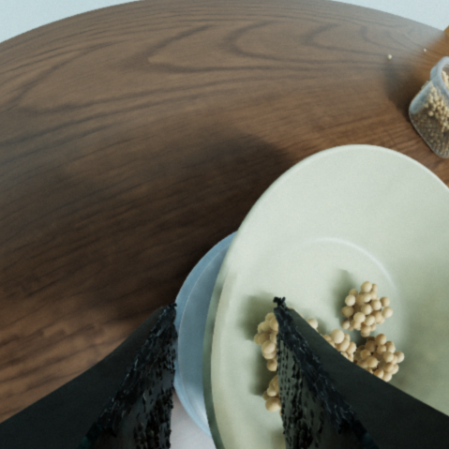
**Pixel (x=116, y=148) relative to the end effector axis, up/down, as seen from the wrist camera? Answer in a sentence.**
In the gripper frame, the vertical correction needed to align with pixel (x=116, y=148) is 3.6 centimeters up.

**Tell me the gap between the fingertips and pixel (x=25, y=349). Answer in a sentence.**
Pixel (x=25, y=349) lies roughly 13.9 centimeters from the fingertips.

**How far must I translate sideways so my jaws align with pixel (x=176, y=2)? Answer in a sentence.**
The arm's lateral step to align the jaws with pixel (x=176, y=2) is 5.3 centimeters to the left.

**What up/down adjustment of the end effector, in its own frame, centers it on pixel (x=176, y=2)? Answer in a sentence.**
The TCP, moving up or down in the tool frame to center on pixel (x=176, y=2), needs to go 18.4 centimeters up.

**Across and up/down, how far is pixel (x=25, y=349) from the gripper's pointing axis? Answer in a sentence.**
In the gripper's own frame, pointing the fingers straight at pixel (x=25, y=349) calls for a shift of 12.5 centimeters to the left and 5.6 centimeters down.

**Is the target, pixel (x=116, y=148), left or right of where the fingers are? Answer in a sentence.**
Pixel (x=116, y=148) is positioned to the gripper's left.

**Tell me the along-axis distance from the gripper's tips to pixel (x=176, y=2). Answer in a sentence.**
Counting only the direction the gripper points, pixel (x=176, y=2) is ahead of the jaw tips by 27.0 centimeters.

